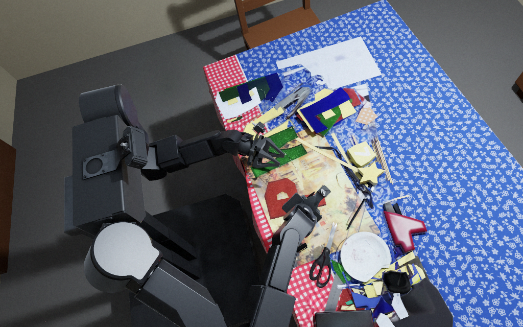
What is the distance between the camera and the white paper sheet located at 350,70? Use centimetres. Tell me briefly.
The white paper sheet located at 350,70 lies at roughly 145.2 cm from the camera.
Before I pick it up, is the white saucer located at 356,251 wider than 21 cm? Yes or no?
no
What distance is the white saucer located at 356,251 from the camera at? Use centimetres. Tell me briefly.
From the lens, the white saucer located at 356,251 is about 113.2 cm away.
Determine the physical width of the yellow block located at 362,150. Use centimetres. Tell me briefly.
The true width of the yellow block located at 362,150 is 7.8 cm.
